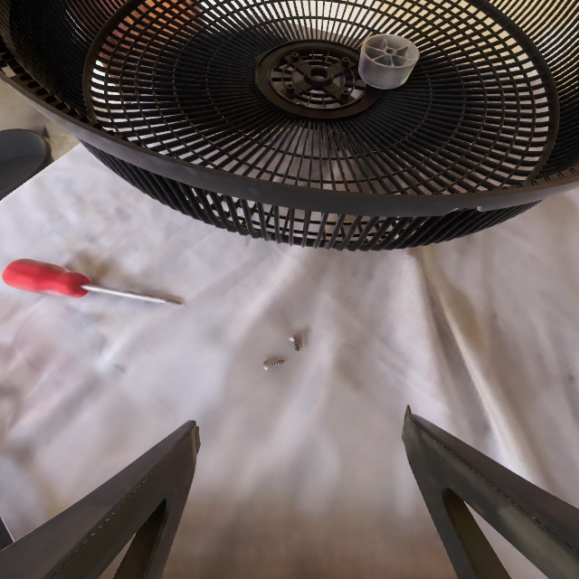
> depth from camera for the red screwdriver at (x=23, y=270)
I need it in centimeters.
14.0 cm
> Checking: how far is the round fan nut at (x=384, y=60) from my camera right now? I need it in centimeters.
19.7 cm
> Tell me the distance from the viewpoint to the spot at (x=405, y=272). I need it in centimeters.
15.4 cm
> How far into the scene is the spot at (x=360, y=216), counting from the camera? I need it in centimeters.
8.5 cm
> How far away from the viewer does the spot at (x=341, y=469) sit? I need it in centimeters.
11.6 cm
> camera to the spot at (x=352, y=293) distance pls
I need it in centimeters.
15.4 cm
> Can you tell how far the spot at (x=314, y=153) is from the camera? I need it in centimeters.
20.9 cm
